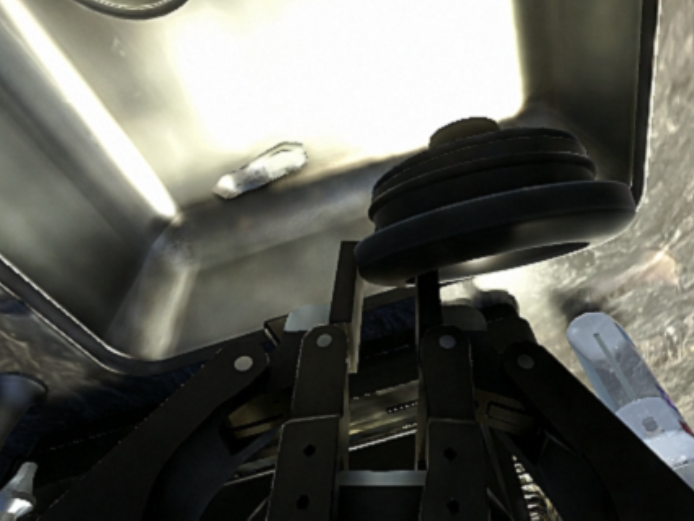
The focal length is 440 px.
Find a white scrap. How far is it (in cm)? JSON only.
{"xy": [241, 181], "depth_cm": 39.6}
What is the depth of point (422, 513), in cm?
7.8
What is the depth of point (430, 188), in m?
0.120
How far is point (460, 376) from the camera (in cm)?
10.4
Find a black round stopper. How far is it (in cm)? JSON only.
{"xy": [538, 214], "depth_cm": 10.5}
